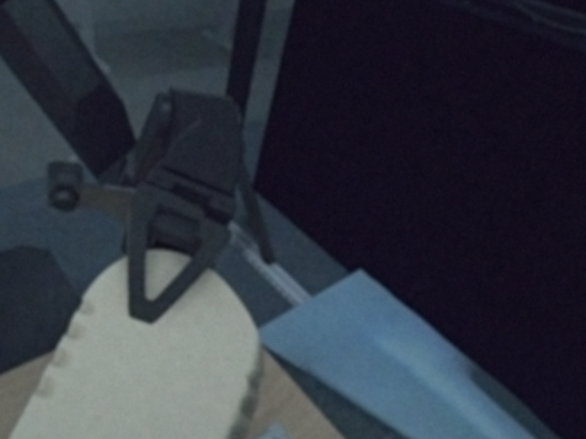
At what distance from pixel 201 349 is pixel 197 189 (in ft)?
0.350

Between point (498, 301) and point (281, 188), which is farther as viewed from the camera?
point (281, 188)

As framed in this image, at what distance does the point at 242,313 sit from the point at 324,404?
1149 mm

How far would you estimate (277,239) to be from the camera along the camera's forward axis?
6.008ft

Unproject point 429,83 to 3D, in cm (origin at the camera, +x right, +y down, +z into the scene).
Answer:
(35.9, -37.5, 133.4)

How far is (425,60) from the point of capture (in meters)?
1.304

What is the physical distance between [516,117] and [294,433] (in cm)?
98.3

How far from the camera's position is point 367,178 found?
5.085 ft

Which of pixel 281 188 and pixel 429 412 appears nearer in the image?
pixel 429 412

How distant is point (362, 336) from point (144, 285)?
1310 millimetres

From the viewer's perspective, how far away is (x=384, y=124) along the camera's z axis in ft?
4.757

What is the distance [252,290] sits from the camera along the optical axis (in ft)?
5.117

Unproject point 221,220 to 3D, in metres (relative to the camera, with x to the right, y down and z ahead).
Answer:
(-0.053, 0.002, 0.289)

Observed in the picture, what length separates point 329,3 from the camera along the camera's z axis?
147.1 centimetres

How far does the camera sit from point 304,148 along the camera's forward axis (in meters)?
1.722

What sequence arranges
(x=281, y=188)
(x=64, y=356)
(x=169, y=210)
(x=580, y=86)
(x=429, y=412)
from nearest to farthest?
(x=64, y=356) → (x=169, y=210) → (x=580, y=86) → (x=429, y=412) → (x=281, y=188)

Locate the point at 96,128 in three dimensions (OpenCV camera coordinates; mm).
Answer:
(-267, -121, 531)

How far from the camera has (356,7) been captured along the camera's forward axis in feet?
4.637

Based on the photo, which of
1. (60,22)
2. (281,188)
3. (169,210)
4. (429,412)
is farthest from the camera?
(281,188)

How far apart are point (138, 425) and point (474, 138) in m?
1.288

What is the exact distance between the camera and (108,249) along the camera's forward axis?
152.0cm

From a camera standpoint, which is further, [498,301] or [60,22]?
[498,301]

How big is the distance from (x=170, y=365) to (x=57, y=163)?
6.94 inches
